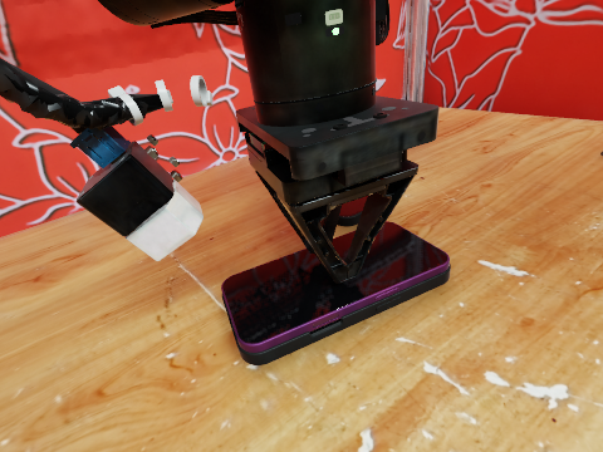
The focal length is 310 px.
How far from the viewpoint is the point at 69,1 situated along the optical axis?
36.0 cm

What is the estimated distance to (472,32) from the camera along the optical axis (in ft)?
1.974

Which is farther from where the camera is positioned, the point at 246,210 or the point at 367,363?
the point at 246,210

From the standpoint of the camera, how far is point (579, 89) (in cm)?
51.6

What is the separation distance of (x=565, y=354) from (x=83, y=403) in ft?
0.855

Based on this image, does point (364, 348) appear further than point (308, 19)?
Yes

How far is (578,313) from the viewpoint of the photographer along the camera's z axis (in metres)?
0.186

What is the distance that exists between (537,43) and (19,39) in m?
0.749

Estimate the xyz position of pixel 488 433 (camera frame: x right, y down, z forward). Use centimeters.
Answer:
(8.0, 9.0, 13.9)

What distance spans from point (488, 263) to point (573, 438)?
11.5cm

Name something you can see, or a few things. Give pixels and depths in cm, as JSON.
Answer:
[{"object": "black phone case", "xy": [344, 324], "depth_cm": 18.6}]

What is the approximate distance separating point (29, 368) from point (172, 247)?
0.499 feet

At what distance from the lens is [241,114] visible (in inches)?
6.87

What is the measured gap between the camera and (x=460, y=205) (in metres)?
0.301

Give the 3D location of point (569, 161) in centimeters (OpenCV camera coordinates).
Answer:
(28.6, -7.0, 35.0)

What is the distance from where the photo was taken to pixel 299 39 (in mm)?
117

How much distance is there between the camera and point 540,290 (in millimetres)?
203

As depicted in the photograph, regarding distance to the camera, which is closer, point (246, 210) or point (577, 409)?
point (577, 409)
